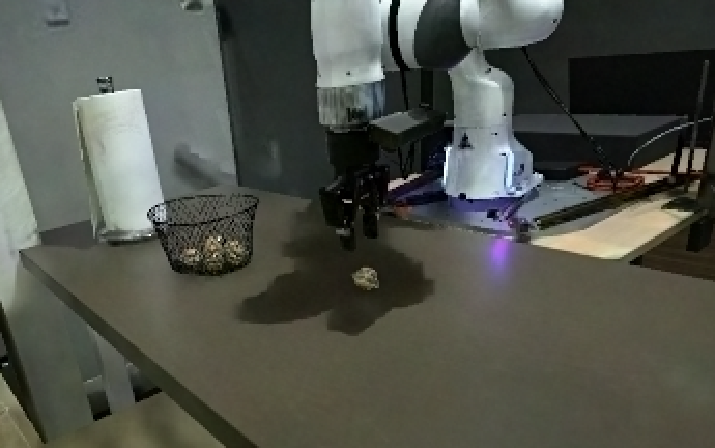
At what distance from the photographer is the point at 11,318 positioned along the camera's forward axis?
1.145m

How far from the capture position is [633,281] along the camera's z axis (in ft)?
2.701

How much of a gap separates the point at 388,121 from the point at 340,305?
26.3 centimetres

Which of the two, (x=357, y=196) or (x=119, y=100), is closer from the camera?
(x=357, y=196)

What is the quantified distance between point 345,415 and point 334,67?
423 millimetres

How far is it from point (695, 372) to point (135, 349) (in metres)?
0.646

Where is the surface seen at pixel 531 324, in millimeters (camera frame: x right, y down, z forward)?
(210, 131, 712)

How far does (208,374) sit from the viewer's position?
619mm

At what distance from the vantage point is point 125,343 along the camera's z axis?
2.357 ft

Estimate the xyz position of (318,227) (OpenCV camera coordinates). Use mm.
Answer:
(-90, 13, 1158)

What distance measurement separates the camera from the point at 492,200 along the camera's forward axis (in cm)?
118.4

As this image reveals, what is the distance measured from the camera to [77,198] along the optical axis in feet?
6.121

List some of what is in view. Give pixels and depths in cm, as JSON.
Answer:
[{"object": "white paper towel roll", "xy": [121, 152], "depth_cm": 108.7}]

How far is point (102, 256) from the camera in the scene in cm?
106.2

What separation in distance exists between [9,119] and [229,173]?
33.98 inches

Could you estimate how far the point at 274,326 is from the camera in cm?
73.1

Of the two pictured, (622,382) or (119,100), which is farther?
(119,100)

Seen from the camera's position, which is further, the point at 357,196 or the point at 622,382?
the point at 357,196
